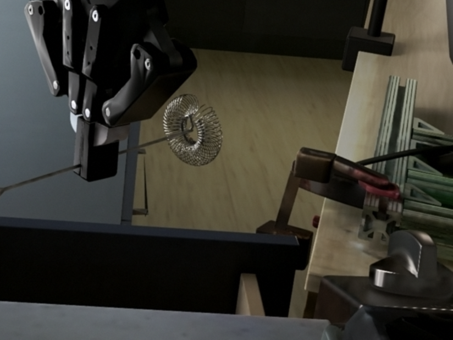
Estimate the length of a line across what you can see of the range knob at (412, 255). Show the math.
Real span ~ 4.0 cm
Edges: (409, 295), (415, 230)
Span in the image = sqrt((415 - 409)**2 + (295 - 230)**2) = 65 px
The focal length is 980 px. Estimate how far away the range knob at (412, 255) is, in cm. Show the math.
Distance from the camera = focal length * real span / span in the image = 980 * 4.0 / 65 = 60.3 cm
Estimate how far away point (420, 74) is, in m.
1.507
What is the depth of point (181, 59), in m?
0.501
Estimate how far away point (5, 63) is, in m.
1.641
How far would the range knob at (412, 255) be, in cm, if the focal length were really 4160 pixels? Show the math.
Distance from the camera = focal length * real span / span in the image = 4160 * 4.0 / 65 = 256.0 cm
